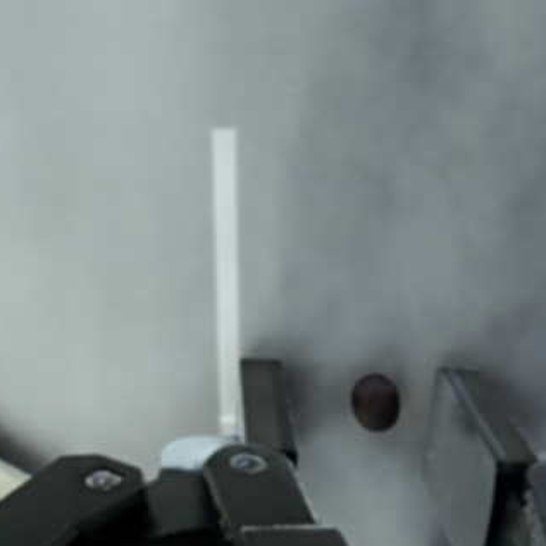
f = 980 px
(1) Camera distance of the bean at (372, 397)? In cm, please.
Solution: 16.7 centimeters, roughly.
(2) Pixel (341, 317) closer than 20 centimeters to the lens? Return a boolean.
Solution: true
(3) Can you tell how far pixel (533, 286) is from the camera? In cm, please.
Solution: 16.6 centimeters, roughly.
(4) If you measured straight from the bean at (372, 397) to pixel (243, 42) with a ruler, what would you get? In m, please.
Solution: roughly 0.062 meters
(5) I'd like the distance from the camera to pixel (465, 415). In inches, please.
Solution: About 5.9 inches.
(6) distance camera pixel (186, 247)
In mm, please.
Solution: About 159 millimeters from the camera.
